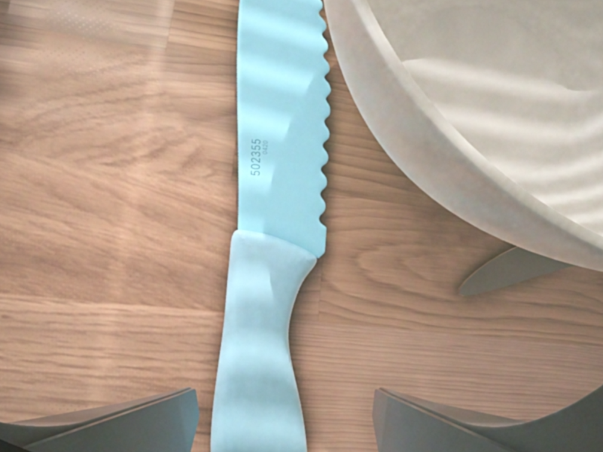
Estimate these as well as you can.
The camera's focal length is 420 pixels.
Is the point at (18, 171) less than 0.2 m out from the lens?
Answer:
Yes.
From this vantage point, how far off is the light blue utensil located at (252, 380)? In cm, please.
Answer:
13.9 cm.
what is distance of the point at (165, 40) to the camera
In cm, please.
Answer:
17.6 cm.
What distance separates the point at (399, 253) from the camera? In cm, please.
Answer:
17.4 cm.
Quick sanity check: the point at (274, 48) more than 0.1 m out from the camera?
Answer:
Yes.
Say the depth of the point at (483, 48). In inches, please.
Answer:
7.9 in.
